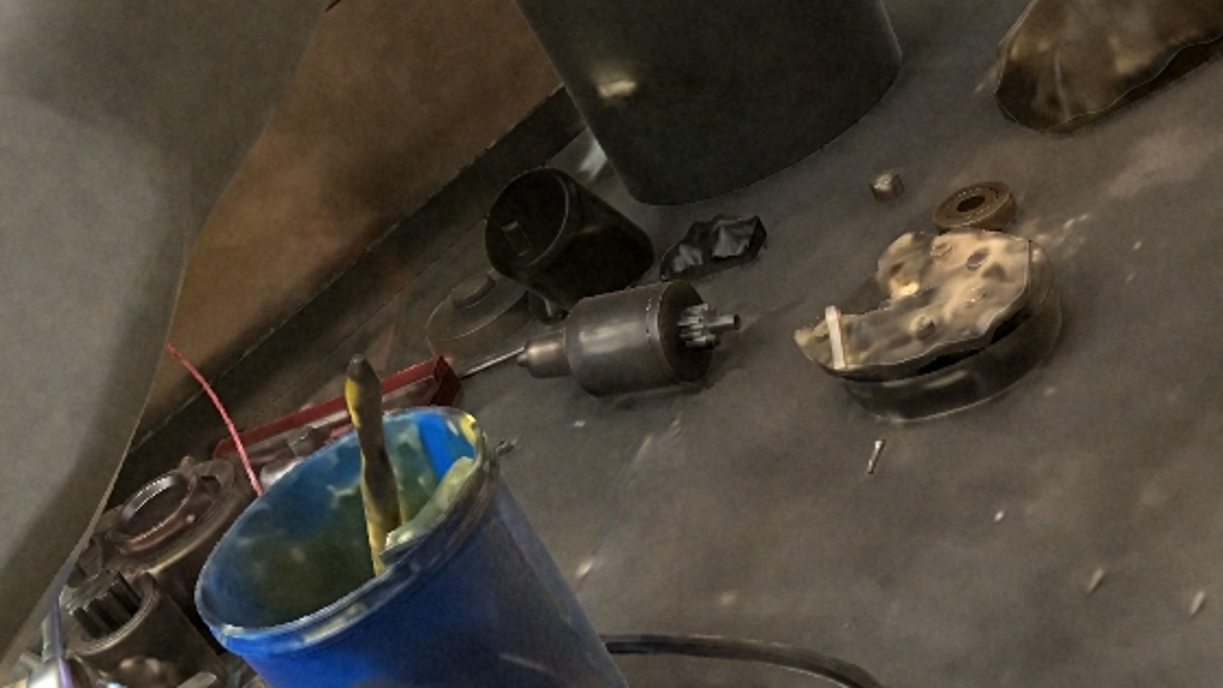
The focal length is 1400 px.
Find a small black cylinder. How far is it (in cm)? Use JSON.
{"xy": [571, 232], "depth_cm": 82.2}
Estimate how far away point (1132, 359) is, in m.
0.572
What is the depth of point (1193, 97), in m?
0.714
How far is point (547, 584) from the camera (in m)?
0.467
